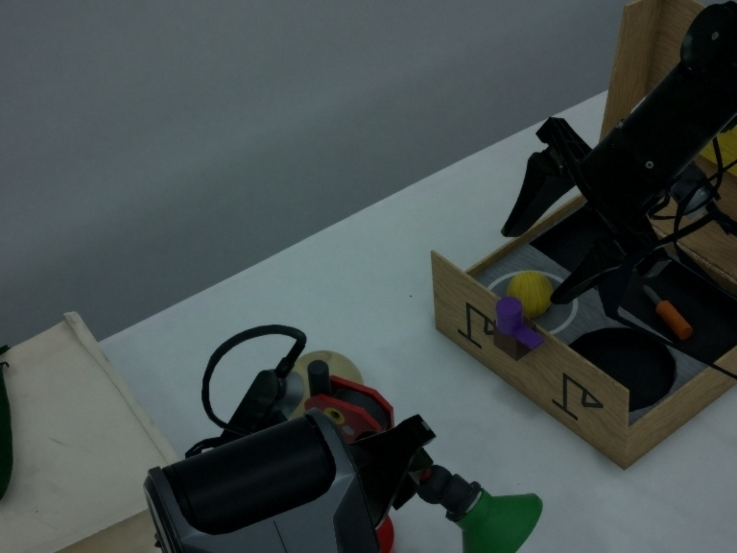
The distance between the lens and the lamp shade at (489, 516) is 140 centimetres.
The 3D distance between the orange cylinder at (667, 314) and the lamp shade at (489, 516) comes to 32 centimetres.
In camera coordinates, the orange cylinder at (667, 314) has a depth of 165 centimetres.
